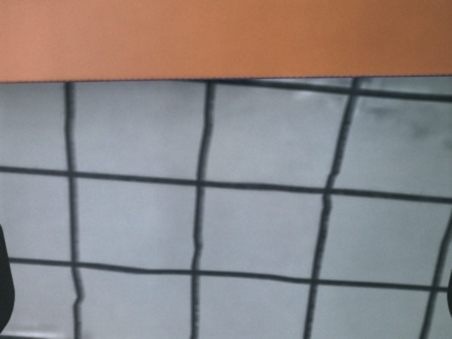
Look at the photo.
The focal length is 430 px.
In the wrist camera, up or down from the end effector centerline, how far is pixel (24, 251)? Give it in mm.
down by 43
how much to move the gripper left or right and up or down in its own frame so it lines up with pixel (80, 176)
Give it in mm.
left by 54, down by 12
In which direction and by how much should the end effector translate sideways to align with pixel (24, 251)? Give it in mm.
left by 79
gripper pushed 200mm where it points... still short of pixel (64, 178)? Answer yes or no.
no
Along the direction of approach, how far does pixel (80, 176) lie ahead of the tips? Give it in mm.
70
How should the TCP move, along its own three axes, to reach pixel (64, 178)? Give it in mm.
left by 60, down by 13, forward by 70
